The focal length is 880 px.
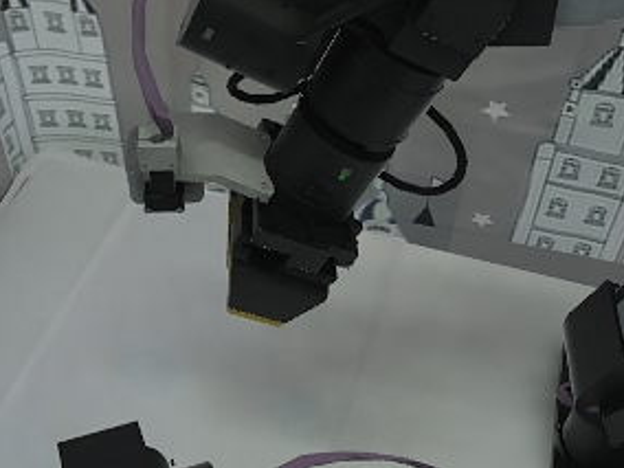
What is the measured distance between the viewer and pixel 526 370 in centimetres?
73.0

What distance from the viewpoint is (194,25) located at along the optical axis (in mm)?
399

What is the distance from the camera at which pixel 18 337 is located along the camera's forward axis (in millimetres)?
729

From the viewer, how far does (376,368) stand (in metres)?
0.724

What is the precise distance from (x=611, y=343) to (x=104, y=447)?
1.112 ft

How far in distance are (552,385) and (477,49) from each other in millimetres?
415

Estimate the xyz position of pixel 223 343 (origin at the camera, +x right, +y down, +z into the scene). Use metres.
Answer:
(-0.076, 0.093, 0.735)

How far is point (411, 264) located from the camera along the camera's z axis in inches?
31.83

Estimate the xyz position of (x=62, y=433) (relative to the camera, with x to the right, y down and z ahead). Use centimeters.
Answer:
(-19.5, 15.6, 66.5)

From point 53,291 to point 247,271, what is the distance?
1.149 ft

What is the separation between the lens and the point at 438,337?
75.0 cm

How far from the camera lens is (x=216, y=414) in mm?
685

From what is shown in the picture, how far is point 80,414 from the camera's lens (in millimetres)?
678

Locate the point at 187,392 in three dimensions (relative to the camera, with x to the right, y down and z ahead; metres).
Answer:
(-0.101, 0.128, 0.698)

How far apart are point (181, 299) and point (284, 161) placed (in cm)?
33.4

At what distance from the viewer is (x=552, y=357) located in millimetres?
741

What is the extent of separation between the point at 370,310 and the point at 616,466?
235mm

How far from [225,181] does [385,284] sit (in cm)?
35.8
